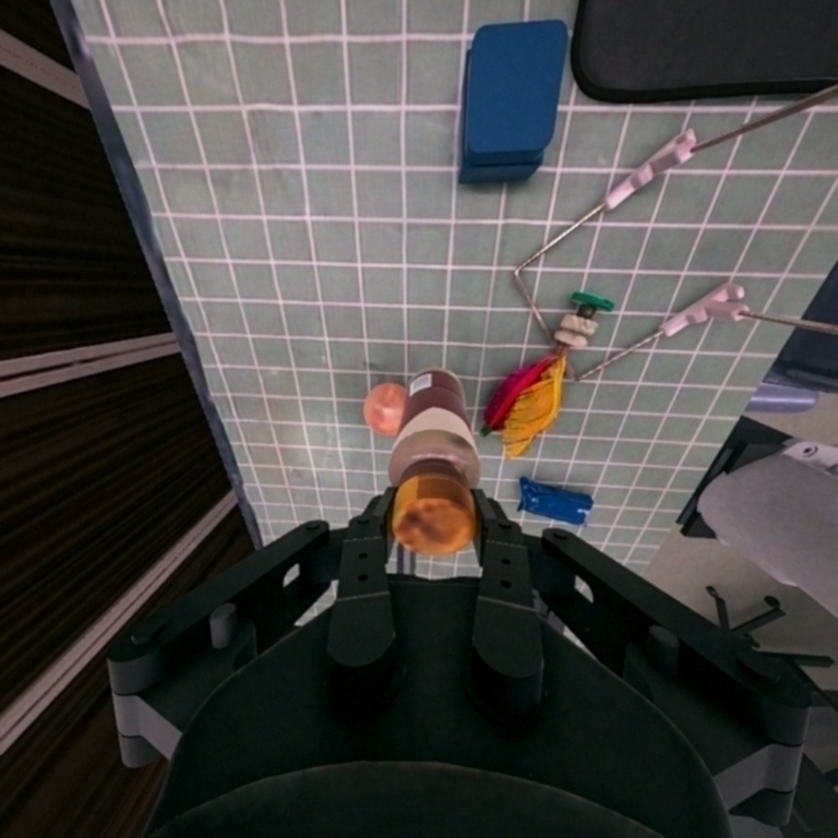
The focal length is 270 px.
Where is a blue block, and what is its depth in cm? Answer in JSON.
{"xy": [519, 81], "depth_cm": 17.6}
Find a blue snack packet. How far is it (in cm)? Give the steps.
Pixel: (573, 513)
Edges: (521, 493), (589, 510)
Span in pixels = √((589 - 521)² + (510 - 493)²) = 70 px
Physical span ≈ 9.5 cm
Depth = focal length × physical span / span in pixels = 270 × 9.5 / 70 = 36.6 cm
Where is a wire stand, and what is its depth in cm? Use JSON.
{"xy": [667, 160], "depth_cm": 20.4}
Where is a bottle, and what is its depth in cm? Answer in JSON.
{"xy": [440, 438], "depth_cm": 14.4}
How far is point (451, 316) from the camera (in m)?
0.300
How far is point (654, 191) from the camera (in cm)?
24.2
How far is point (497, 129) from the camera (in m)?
0.187
